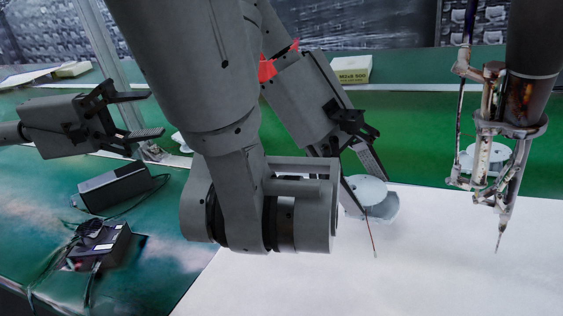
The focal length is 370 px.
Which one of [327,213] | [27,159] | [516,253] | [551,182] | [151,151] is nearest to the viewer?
[327,213]

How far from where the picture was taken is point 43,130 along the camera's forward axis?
58.7cm

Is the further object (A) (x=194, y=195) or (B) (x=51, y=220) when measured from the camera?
(B) (x=51, y=220)

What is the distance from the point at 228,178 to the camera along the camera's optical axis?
0.853ft

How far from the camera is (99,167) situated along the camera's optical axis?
0.878 meters

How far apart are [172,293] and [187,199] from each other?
25.5cm

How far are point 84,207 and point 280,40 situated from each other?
0.535 meters

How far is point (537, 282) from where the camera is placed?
415 millimetres

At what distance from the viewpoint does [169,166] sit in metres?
0.820

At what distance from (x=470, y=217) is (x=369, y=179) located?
0.149 metres

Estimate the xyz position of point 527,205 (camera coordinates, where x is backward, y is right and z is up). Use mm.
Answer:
(-517, 339, -66)

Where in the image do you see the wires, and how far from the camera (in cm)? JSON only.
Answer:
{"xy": [39, 278], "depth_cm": 55.9}

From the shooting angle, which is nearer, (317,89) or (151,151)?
(317,89)

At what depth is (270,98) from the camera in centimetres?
45.1

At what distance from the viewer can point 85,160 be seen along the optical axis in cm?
92.3

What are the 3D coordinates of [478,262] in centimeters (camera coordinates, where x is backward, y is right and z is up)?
(-45.2, 23.8, -12.6)

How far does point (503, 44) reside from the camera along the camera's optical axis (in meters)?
1.135

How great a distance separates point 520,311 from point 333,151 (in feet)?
0.856
